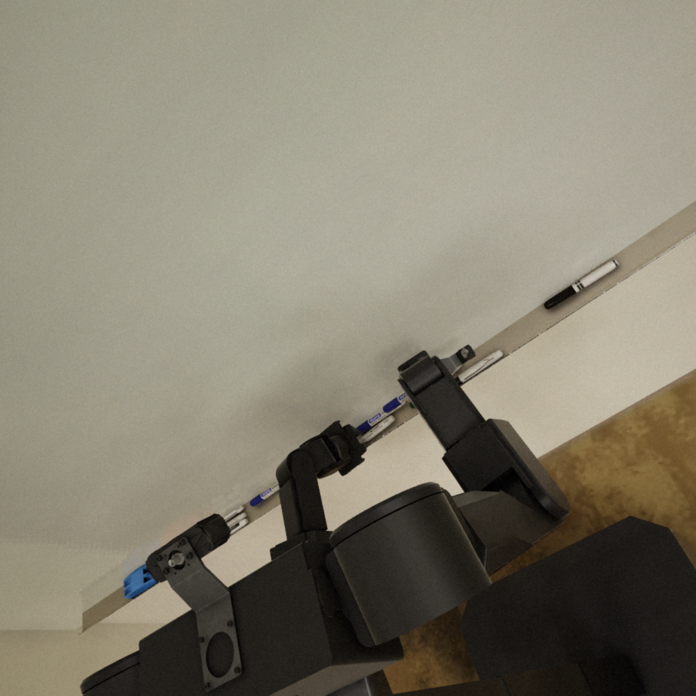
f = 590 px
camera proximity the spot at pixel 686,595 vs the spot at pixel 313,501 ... the spot at pixel 313,501
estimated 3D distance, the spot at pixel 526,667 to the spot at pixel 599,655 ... 0.2 m
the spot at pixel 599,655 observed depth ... 1.4 m
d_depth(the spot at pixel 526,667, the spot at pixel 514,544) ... 0.8 m
